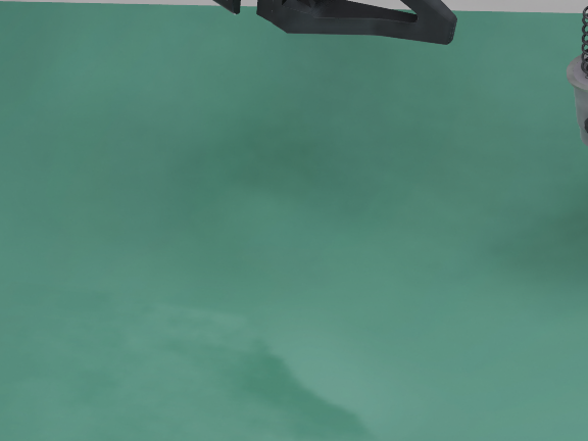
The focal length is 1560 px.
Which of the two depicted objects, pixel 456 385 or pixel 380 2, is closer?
pixel 456 385

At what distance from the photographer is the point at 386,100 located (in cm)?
81.9

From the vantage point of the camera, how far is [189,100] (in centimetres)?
86.0

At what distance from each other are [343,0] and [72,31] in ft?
1.106

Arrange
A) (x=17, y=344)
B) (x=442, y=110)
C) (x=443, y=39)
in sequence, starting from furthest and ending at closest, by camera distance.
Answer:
(x=442, y=110), (x=17, y=344), (x=443, y=39)

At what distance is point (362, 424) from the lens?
0.638m

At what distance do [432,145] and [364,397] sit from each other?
0.575 feet

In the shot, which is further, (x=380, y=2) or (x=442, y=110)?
(x=380, y=2)

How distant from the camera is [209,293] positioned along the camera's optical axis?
72.5 centimetres

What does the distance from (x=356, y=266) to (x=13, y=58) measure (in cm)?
31.9

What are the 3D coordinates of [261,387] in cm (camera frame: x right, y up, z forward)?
(-1.4, -7.2, 66.8)

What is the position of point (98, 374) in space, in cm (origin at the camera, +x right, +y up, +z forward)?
(-8.8, -6.9, 69.7)

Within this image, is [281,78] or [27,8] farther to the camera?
[27,8]

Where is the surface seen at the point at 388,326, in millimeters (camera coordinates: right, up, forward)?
(41, -46, 681)

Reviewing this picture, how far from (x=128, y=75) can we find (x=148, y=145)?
77 millimetres

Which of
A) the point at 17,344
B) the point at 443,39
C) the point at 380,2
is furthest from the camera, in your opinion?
the point at 380,2

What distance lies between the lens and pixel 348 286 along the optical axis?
2.322 ft

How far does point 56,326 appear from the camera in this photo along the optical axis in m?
0.730

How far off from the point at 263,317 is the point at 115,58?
267mm

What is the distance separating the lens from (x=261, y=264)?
0.733 m

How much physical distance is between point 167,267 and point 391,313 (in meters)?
0.121

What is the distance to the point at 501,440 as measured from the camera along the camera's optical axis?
61.5 centimetres

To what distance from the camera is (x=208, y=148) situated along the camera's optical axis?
81.9 cm
